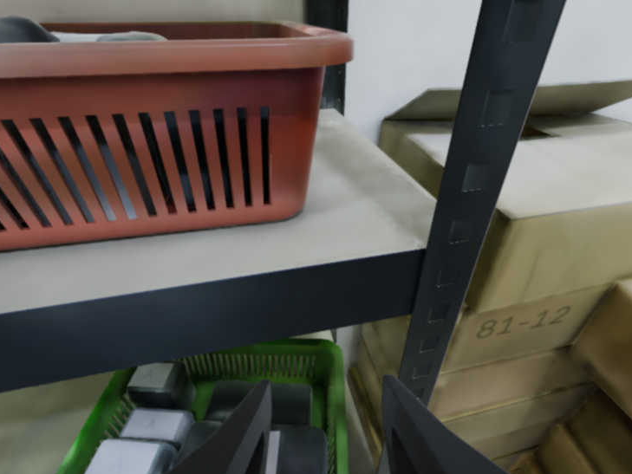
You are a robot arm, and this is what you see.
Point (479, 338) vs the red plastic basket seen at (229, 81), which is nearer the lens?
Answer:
The red plastic basket seen at (229, 81).
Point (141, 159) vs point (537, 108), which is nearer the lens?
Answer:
Point (141, 159).
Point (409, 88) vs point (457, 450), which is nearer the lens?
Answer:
Point (457, 450).
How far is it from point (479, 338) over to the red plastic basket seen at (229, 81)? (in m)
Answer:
0.35 m.
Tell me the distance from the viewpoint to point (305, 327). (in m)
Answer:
0.19 m.
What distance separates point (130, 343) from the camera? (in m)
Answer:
0.16 m.
